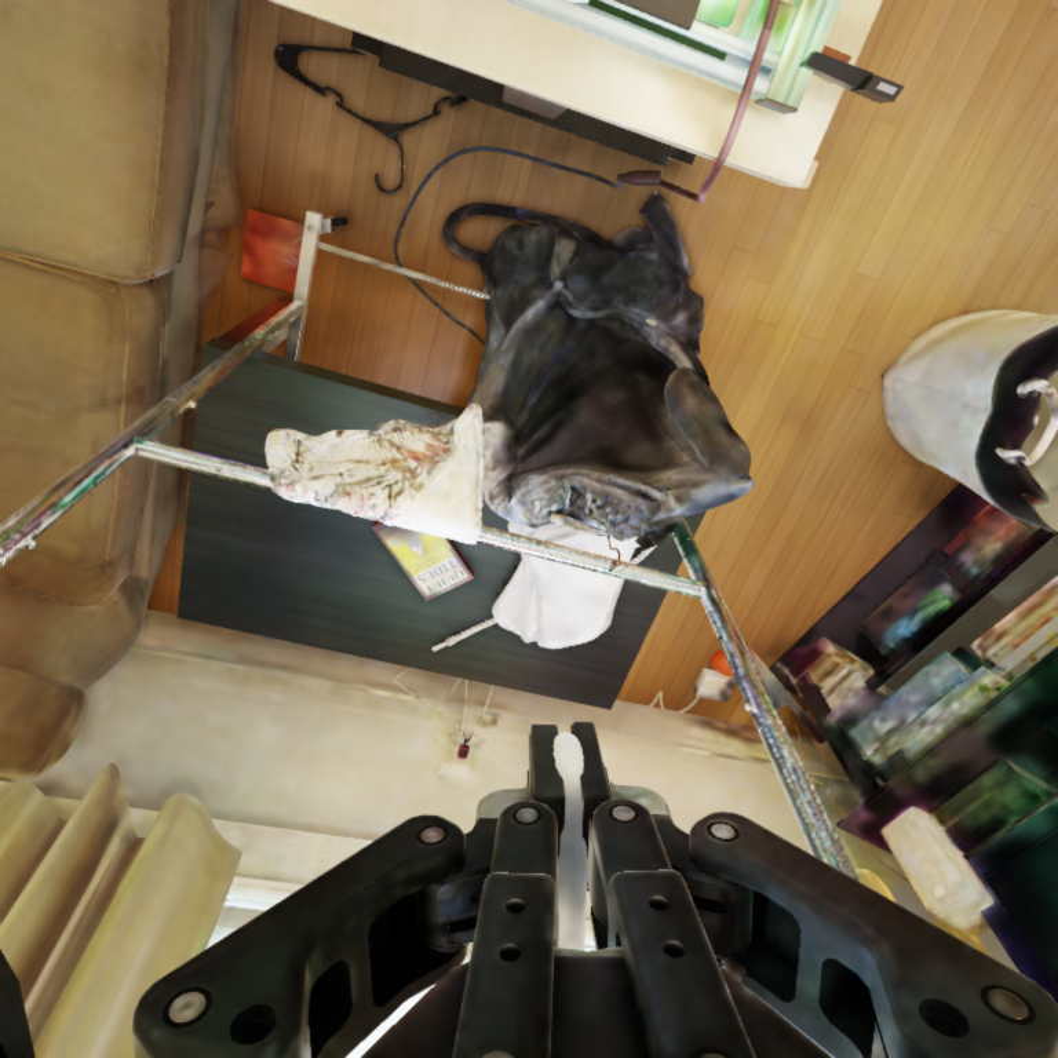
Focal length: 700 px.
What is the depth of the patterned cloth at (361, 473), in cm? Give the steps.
True size ≈ 26.0 cm
Edge pixels: (270, 473), (483, 473)
Size in pixels = 483 − 270 = 213 px
Depth = focal length × true size / size in pixels = 700 × 26.0 / 213 = 85.4 cm
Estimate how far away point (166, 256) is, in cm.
109.9
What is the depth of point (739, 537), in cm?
184.3
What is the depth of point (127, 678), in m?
1.690
